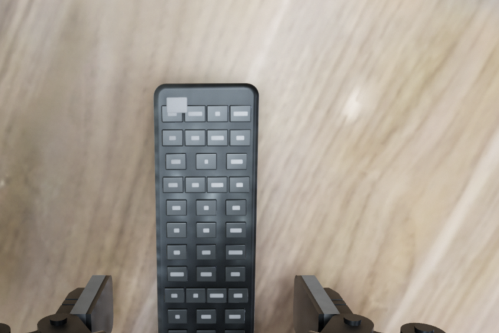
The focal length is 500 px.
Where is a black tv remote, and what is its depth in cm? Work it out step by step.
Position in the image: (190, 161)
Opposite edges: (155, 226), (256, 226)
Size in pixels = 256 - 155 = 101 px
True size ≈ 4.1 cm
Distance from the camera = focal length × true size / size in pixels = 500 × 4.1 / 101 = 20.3 cm
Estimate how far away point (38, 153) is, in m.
0.215
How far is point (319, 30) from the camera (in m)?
0.205
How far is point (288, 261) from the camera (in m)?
0.224
